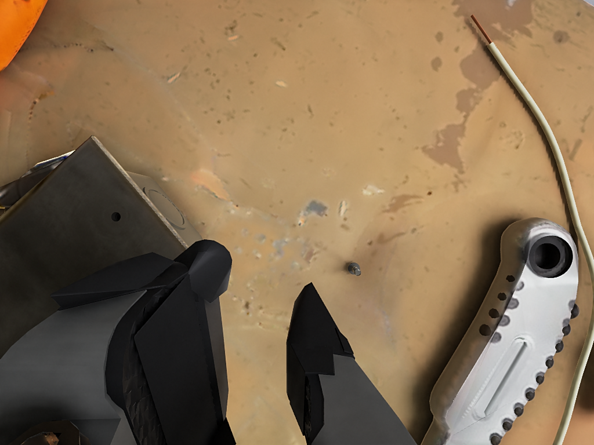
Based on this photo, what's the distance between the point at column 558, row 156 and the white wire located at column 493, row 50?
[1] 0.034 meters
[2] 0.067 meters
[2]
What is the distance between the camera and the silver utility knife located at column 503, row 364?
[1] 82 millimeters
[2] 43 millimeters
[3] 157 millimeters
[3]
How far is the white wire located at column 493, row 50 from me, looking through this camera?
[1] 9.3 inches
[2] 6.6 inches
[2]
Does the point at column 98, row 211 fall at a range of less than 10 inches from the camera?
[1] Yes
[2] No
[1]
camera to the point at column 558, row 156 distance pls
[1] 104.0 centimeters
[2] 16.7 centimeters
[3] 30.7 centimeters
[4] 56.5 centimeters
[2]
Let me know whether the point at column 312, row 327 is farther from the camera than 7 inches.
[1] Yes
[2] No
[2]
